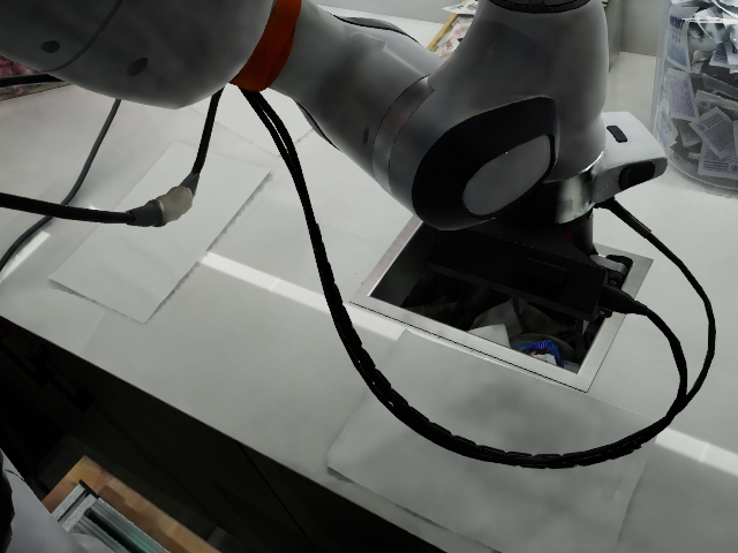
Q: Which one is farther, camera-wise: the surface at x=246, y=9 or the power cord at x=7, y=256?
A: The power cord at x=7, y=256.
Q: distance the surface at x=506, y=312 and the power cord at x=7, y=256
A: Approximately 708 mm.
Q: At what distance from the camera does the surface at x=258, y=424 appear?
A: Approximately 790 mm.
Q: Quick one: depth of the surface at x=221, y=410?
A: Approximately 811 mm.
